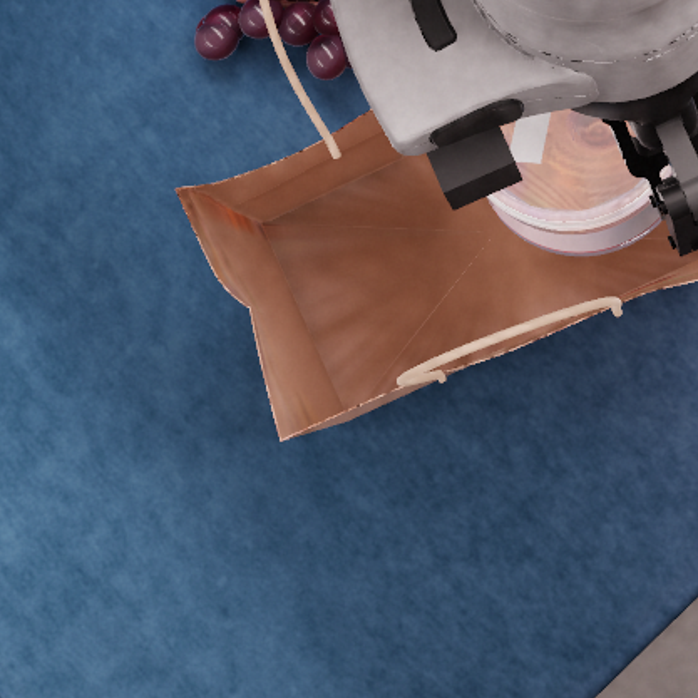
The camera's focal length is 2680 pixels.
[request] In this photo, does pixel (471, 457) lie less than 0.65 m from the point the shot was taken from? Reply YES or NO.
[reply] NO.
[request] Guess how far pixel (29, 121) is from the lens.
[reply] 1.34 m.
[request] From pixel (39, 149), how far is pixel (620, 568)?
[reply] 0.36 m.
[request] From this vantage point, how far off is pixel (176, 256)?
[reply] 1.33 m.
